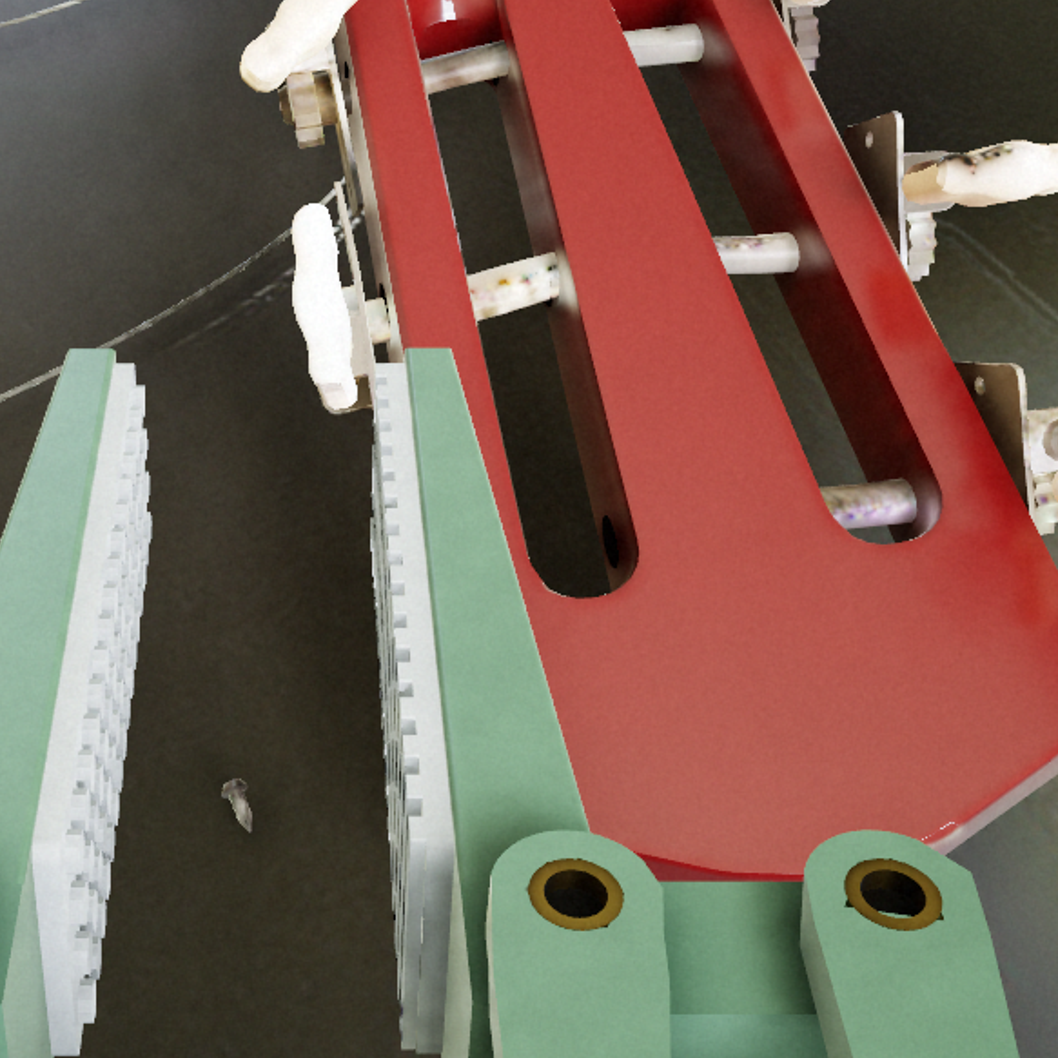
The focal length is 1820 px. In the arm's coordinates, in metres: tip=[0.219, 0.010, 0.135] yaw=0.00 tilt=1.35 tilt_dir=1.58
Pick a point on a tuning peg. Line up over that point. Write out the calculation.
Tuning peg: at (342, 363)
Going straight down, the gripper lands at: (307, 918)
Error right in the image ~ 0.008 m
Error up in the image ~ 0.034 m
Image right, in the arm's axes = (cos(yaw), sin(yaw)) = (cos(0.00), sin(0.00)) = (1.000, 0.000)
Image up, in the arm's axes = (-sin(yaw), cos(yaw)) = (0.000, 1.000)
Move = error right * image right + error up * image up = 0.008 * (1.000, 0.000) + 0.034 * (0.000, 1.000) = (0.008, 0.034) m
Goal = tip + move = (0.219, 0.010) + (0.008, 0.034) = (0.227, 0.044) m
Length of the move = sqrt(0.008**2 + 0.034**2) = 0.035 m
Lined up before the move (within 0.02 m)? 0.035 >= 0.02, so no
